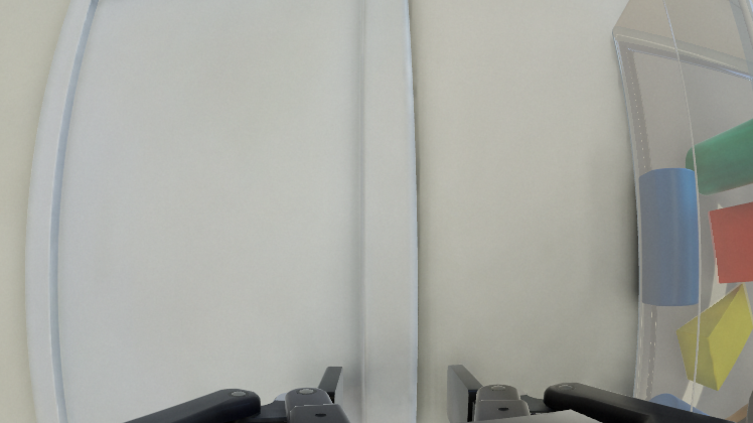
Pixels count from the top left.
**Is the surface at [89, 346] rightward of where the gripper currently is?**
no

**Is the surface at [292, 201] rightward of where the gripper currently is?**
no

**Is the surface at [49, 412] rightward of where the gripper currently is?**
no

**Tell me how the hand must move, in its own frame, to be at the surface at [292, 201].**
43mm left, 76mm up and 17mm forward

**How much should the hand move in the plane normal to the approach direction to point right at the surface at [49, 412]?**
179mm left and 32mm down

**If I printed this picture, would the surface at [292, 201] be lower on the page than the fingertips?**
no

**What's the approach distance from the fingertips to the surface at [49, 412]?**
12mm

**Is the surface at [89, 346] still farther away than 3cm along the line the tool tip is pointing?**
no

